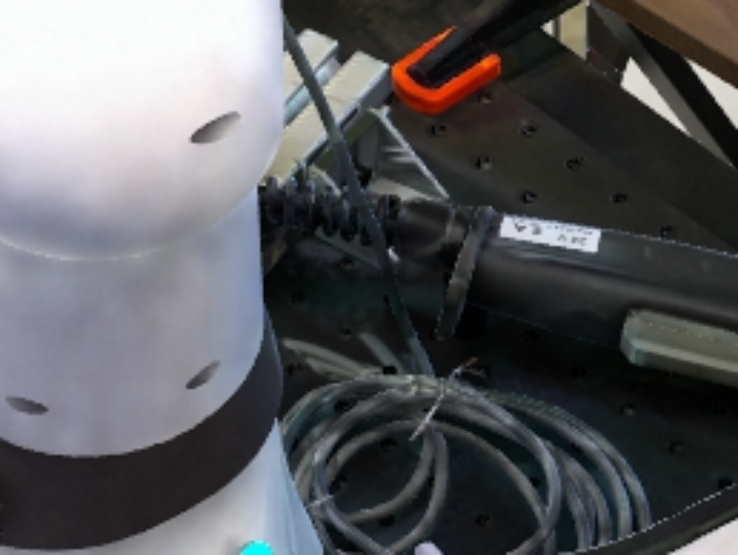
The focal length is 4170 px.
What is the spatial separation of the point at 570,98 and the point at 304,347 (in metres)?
0.176

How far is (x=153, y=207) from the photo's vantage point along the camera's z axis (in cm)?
112.7

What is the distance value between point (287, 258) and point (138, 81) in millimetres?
515

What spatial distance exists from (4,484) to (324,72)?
1.194ft

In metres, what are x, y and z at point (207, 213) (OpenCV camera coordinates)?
(-0.044, -0.018, 1.144)

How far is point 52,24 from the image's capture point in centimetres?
110.3

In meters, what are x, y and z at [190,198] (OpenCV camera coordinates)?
(-0.048, -0.021, 1.132)

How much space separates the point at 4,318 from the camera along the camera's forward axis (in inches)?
49.98

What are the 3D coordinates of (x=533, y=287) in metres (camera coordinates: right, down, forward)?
(0.061, 0.004, 1.542)

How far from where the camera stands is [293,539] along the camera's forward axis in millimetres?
1410

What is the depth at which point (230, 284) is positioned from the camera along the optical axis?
1.292m

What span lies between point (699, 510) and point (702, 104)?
36.92 inches

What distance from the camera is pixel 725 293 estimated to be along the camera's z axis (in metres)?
1.538

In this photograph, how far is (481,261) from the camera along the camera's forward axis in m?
1.546

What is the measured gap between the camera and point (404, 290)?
1605 mm

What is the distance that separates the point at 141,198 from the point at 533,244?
443mm

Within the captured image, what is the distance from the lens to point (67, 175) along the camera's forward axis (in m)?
1.115
